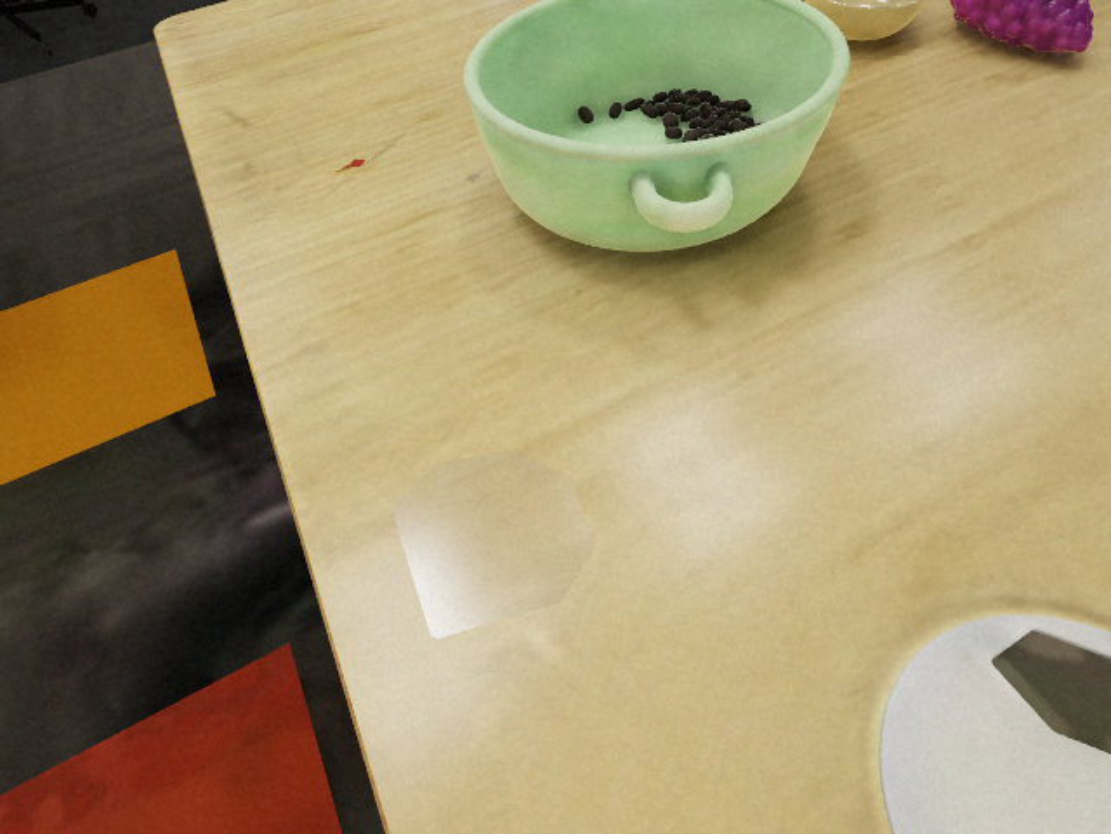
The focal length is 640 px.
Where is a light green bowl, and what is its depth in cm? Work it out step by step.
Location: (684, 183)
Edge pixels: (477, 125), (825, 125)
Apparent size = 825 - 477 = 348 px
Actual size ~ 13.1 cm
Distance from the camera = focal length * actual size / apparent size = 640 * 13.1 / 348 = 24.1 cm
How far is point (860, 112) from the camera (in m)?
0.324
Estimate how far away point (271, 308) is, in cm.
27.1
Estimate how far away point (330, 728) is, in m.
0.945
